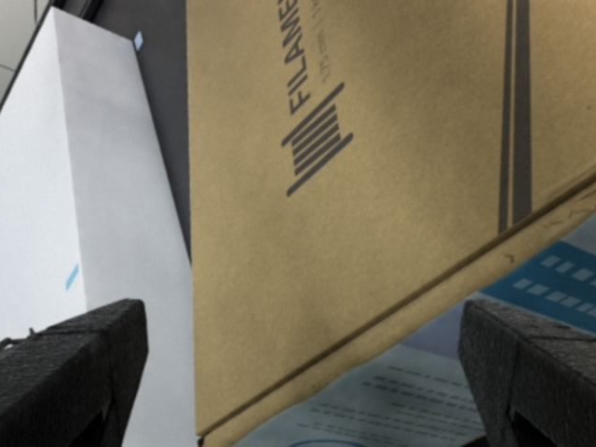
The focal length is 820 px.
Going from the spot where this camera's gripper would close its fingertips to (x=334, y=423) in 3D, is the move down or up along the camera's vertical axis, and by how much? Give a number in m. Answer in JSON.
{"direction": "down", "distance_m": 0.038}

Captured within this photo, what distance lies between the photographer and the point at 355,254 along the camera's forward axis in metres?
0.205

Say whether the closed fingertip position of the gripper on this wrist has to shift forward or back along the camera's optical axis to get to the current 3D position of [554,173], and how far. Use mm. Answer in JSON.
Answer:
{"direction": "forward", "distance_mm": 19}

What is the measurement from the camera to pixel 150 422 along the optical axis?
0.330 m

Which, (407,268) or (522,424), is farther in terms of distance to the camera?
(407,268)

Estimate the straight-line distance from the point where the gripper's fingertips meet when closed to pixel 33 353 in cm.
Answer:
4.9

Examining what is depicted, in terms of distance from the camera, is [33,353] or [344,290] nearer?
[33,353]

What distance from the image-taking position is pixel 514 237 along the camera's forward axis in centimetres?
16.6

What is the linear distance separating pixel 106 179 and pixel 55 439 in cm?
36.6

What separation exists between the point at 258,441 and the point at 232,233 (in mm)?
66

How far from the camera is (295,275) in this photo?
224 millimetres

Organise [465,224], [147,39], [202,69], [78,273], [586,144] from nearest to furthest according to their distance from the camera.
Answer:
[586,144] → [465,224] → [202,69] → [78,273] → [147,39]

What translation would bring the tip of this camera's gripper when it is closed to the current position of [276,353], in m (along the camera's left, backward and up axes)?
(0.007, -0.080, -0.018)

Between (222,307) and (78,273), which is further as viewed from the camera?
(78,273)

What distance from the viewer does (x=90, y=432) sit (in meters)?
0.121

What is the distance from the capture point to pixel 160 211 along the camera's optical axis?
0.459m

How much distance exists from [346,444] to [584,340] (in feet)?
0.445

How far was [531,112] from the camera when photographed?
170 millimetres

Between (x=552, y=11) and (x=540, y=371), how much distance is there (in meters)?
0.092

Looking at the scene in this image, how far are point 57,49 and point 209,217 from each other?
31.8 cm

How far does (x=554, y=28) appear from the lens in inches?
6.76

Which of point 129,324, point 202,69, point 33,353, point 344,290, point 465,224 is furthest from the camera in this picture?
point 202,69

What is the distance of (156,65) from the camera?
571 millimetres

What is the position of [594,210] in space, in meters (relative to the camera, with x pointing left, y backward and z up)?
(-0.055, -0.154, 0.002)

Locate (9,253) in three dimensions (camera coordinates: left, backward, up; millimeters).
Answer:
(174, -491, -18)

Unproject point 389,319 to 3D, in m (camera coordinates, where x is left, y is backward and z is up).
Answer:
(-0.021, -0.189, -0.022)
